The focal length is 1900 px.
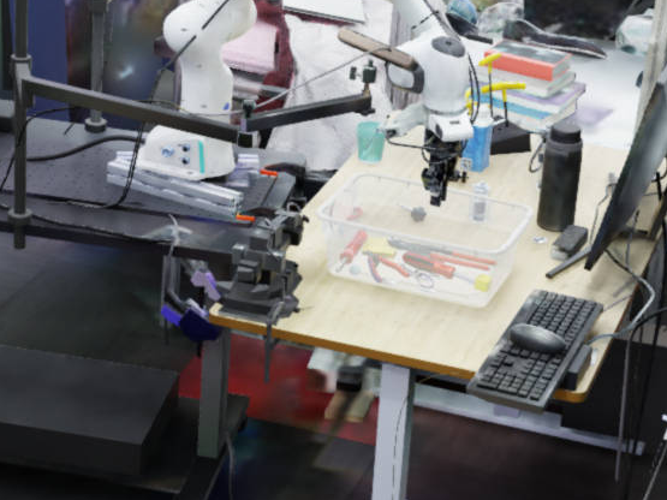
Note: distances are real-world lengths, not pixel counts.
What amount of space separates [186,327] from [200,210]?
429 millimetres

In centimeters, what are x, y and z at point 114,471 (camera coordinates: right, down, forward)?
(-50.9, 51.6, 441.1)

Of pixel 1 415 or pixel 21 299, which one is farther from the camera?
pixel 21 299

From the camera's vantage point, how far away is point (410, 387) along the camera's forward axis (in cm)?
366.3

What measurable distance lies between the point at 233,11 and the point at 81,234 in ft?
1.889

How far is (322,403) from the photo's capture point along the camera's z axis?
4.964 meters

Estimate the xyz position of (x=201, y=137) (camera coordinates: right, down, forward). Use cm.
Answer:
(-28.7, -24.4, 411.4)

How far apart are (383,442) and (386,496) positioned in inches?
4.83

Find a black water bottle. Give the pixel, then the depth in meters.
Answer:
(553, 184), 4.067 meters

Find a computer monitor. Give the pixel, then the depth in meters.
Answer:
(648, 148), 3.698 meters

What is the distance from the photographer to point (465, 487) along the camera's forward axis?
15.214 ft

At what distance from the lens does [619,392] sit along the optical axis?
15.686 feet

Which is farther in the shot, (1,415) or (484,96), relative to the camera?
(484,96)

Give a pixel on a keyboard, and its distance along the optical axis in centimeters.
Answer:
(522, 387), 335.6 centimeters

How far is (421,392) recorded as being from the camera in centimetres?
498.5

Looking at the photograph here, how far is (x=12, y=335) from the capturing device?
5.203 metres

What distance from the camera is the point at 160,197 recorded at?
4168mm

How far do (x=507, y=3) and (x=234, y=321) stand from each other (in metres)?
1.998

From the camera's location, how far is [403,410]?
3675 mm

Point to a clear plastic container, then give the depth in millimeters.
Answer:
(468, 239), 3950 millimeters

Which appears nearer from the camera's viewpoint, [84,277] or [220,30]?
[220,30]
